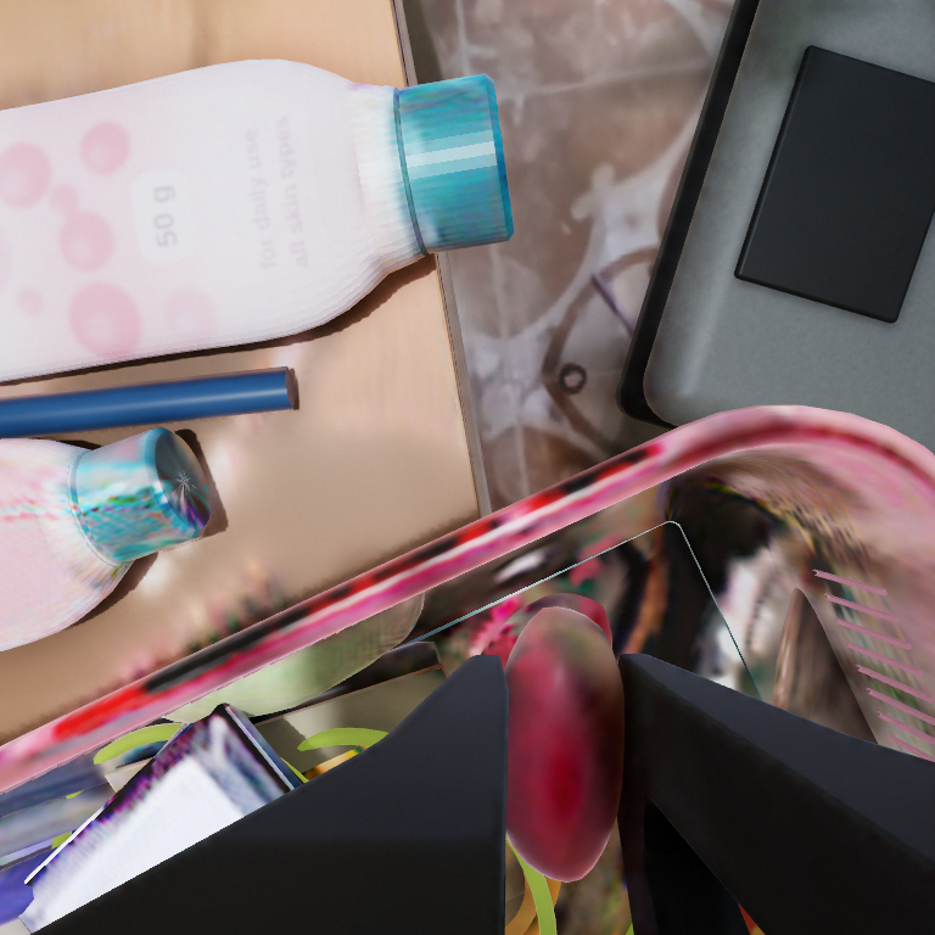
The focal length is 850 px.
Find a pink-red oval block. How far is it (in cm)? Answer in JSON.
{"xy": [561, 761], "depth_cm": 7.7}
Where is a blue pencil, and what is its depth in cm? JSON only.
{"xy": [223, 395], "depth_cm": 15.4}
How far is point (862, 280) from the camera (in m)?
0.739
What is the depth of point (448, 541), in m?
0.101
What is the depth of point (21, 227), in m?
0.144
